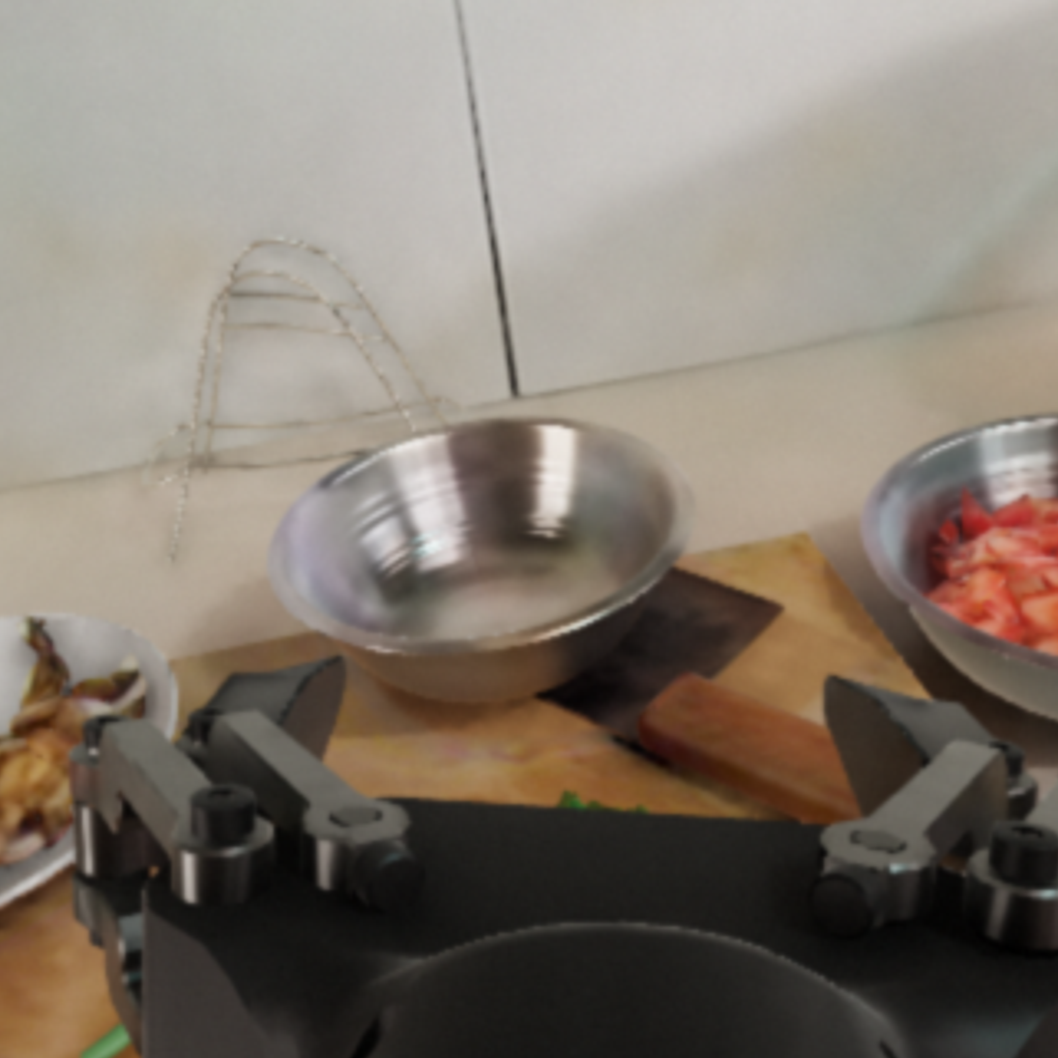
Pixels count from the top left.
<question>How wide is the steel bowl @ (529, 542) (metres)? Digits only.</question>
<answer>0.157</answer>
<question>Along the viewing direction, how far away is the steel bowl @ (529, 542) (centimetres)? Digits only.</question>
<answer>55.9</answer>
